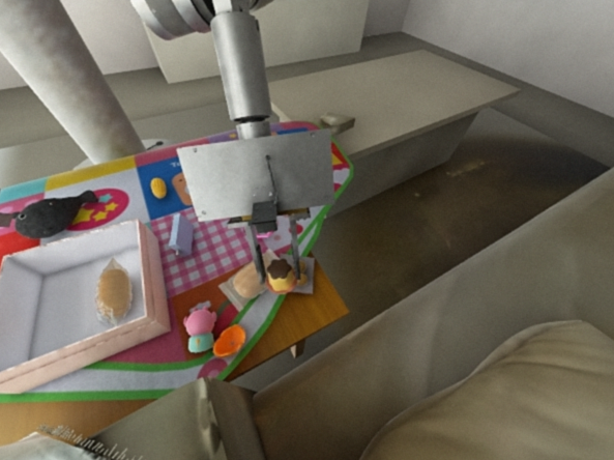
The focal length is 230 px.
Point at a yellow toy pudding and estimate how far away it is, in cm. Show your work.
Location: (280, 268)
Opposite edges: (282, 259), (282, 294)
Size in pixels = 294 − 259 = 35 px
Real size ≈ 5.1 cm
Depth = focal length × real size / size in pixels = 230 × 5.1 / 35 = 33.5 cm
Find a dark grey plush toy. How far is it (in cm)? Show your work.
Location: (46, 221)
Opposite edges: (51, 197), (62, 230)
Size in pixels = √((62 − 51)² + (230 − 197)²) = 35 px
Real size ≈ 6.6 cm
Depth = focal length × real size / size in pixels = 230 × 6.6 / 35 = 43.4 cm
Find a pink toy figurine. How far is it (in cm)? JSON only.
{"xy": [203, 317], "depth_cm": 33.8}
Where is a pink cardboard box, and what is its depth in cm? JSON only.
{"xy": [16, 357], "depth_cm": 31.7}
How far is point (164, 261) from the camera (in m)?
0.435
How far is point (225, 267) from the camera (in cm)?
43.1
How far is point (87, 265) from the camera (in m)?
0.419
